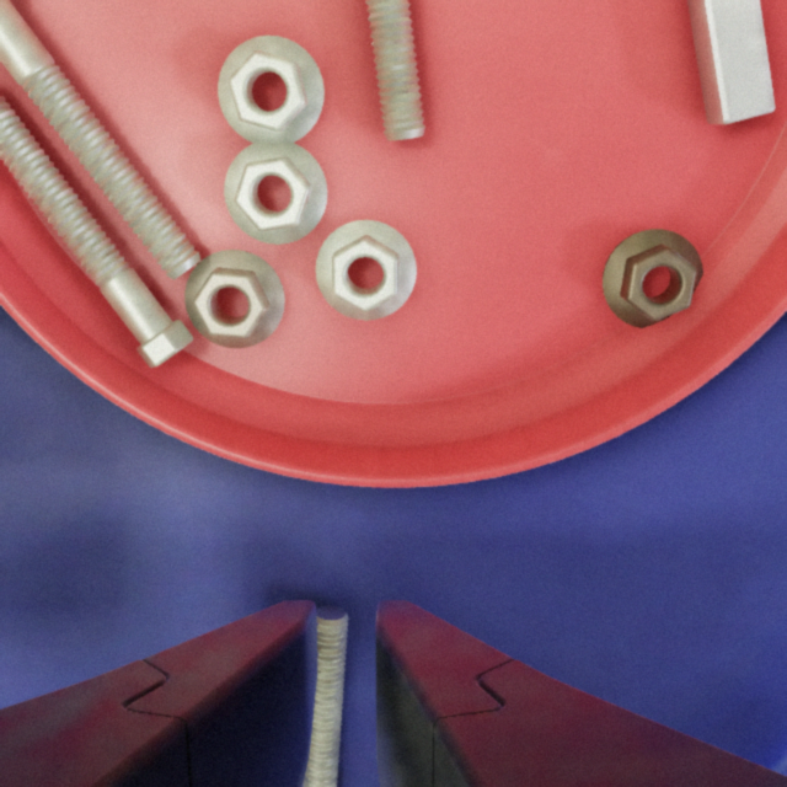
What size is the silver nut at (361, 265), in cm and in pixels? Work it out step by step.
True span ≈ 1.4 cm
Edges: (330, 234), (402, 306)
Apparent span = sqrt((402 - 330)^2 + (306 - 234)^2) = 102 px
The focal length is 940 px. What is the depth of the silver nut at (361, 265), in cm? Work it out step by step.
Depth = focal length * true span / apparent span = 940 * 1.4 / 102 = 12.9 cm
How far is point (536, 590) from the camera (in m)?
0.149
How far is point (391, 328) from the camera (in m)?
0.134
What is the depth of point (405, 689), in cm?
8.1
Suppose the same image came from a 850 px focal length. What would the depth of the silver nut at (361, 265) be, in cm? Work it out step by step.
Depth = focal length * true span / apparent span = 850 * 1.4 / 102 = 11.7 cm
